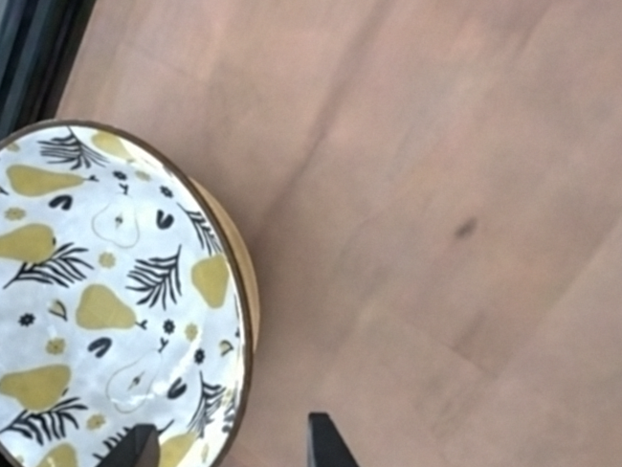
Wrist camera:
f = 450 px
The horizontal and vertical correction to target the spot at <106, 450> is 48 mm to the left and 55 mm down.
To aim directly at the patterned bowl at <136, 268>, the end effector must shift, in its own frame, down.
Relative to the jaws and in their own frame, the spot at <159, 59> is 37 mm to the left, 63 mm up and 124 mm forward.
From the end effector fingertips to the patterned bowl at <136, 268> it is 101 mm.
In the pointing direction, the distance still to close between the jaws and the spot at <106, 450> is 39 mm.
